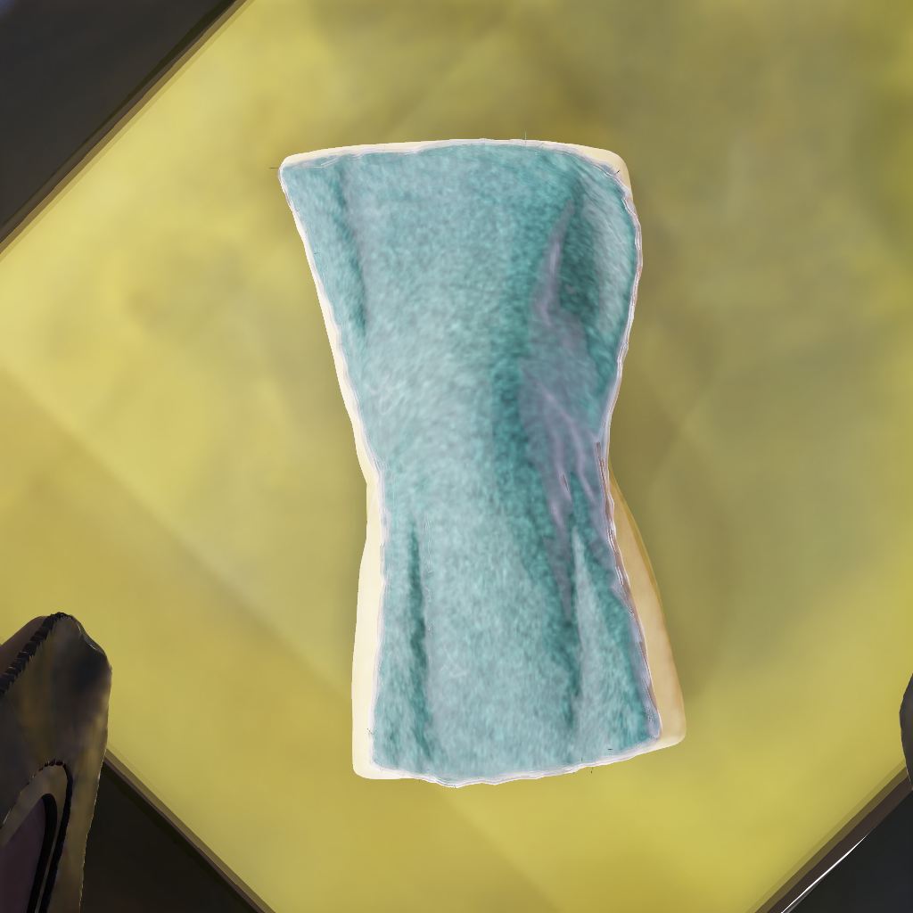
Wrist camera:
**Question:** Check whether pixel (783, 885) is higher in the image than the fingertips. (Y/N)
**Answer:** N.

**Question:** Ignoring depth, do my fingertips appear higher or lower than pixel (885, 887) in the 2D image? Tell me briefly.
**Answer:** The fingertips are higher in the 2D image.

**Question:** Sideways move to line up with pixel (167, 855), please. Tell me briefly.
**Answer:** Approximately 52 millimetres left.

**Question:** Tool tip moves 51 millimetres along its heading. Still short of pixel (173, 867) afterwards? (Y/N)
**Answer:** N

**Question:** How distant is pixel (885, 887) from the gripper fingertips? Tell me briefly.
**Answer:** Around 99 millimetres to pixel (885, 887).

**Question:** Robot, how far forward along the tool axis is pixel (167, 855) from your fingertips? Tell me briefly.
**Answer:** Still 30 millimetres.

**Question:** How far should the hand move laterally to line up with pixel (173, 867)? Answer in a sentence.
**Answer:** It comes to 50 millimetres left.

